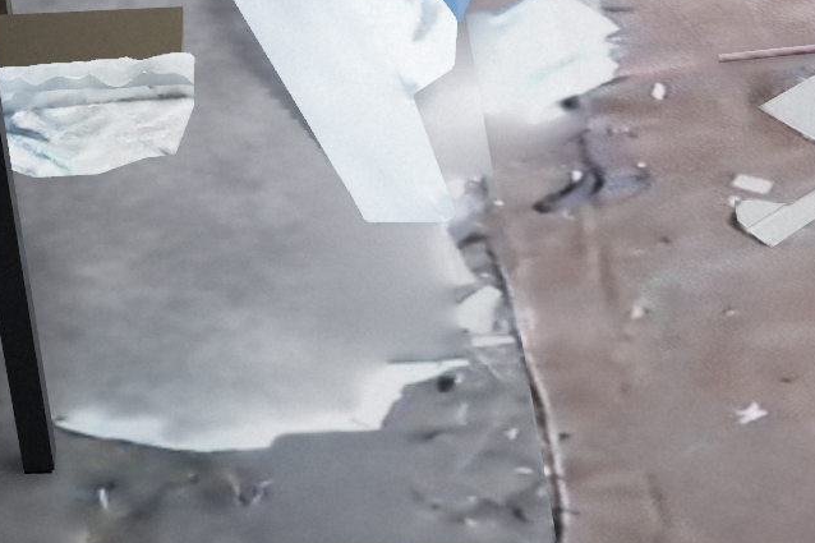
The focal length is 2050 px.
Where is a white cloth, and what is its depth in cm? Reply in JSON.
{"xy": [55, 105], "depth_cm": 279.9}
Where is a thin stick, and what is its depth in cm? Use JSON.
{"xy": [786, 50], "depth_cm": 382.8}
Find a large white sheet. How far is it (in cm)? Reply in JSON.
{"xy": [355, 5], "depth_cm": 368.8}
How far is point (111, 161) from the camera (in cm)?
281.2
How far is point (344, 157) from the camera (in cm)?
357.5
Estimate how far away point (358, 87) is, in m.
3.638
